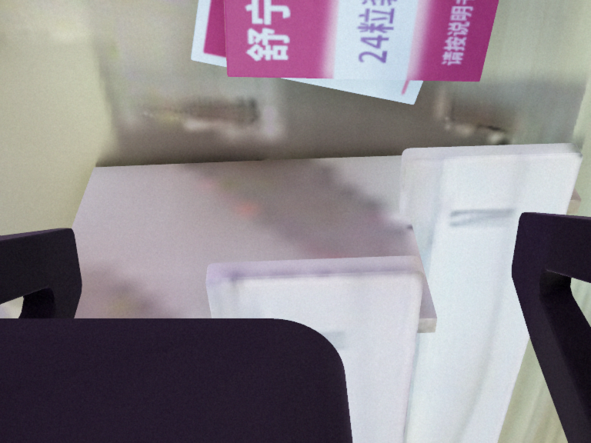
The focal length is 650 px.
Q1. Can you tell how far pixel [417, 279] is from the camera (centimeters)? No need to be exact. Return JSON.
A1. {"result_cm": 19}

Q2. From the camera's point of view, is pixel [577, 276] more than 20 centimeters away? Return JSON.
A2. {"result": false}

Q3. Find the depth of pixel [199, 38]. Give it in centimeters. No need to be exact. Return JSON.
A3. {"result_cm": 20}

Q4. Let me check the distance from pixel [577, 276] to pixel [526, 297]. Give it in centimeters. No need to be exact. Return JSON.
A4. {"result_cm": 2}

